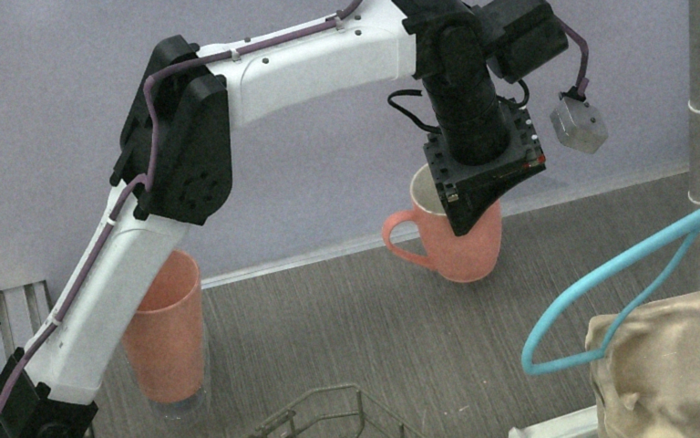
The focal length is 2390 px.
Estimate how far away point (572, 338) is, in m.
2.249
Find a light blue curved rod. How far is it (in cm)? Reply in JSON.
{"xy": [688, 226], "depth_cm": 165.2}
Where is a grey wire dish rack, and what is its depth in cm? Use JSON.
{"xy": [289, 408], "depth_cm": 207.7}
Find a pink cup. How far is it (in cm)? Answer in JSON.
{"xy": [184, 383], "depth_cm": 217.2}
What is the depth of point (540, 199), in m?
2.462
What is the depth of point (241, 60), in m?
1.947
